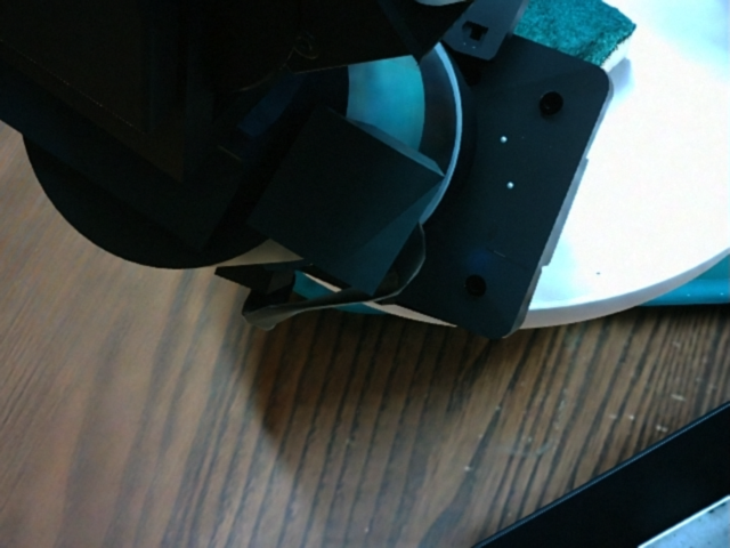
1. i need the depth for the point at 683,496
45.4 centimeters.
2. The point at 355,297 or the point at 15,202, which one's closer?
The point at 355,297.
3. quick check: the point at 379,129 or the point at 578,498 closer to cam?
The point at 379,129.
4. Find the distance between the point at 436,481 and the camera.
48.6 centimeters.
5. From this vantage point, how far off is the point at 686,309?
51.9 centimeters.
